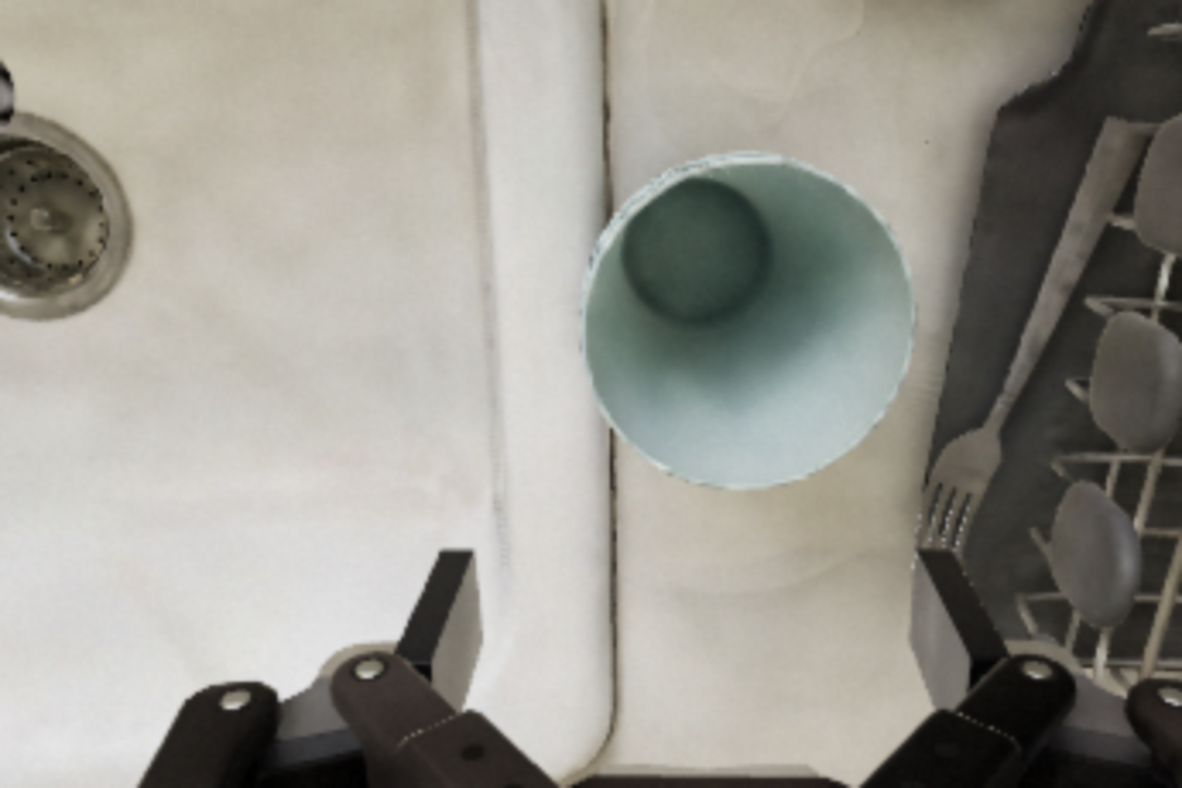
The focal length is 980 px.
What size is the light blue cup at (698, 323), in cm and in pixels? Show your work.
Physical size ≈ 9.1 cm
Endpoints: (579, 323), (917, 323)
Size in pixels = 917 − 579 = 338 px
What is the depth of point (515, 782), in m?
0.120
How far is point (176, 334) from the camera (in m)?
0.566
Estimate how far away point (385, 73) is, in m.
0.528
